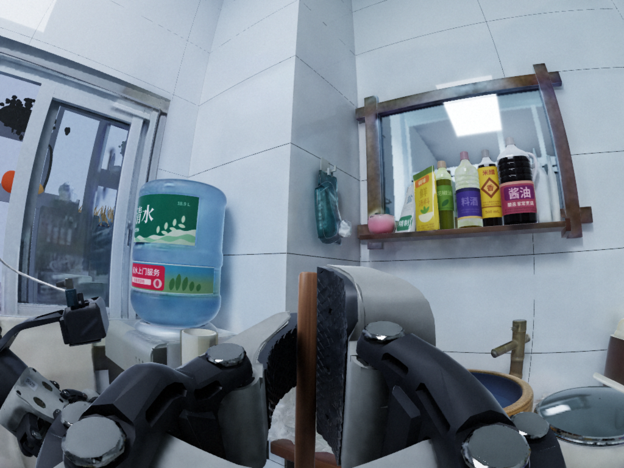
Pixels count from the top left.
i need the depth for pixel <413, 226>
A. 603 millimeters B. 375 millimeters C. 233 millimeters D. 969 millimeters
D
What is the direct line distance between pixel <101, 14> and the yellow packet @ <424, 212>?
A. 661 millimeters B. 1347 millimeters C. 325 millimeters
B
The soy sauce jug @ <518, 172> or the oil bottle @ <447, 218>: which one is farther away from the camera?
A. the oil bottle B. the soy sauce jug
A
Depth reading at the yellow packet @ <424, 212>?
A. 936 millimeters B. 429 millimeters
A
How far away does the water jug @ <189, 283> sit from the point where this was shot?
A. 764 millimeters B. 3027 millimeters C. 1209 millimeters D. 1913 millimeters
A
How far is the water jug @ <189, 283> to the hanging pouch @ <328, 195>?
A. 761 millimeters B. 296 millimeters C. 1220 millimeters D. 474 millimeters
D
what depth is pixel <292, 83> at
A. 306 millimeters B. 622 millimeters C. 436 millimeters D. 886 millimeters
D
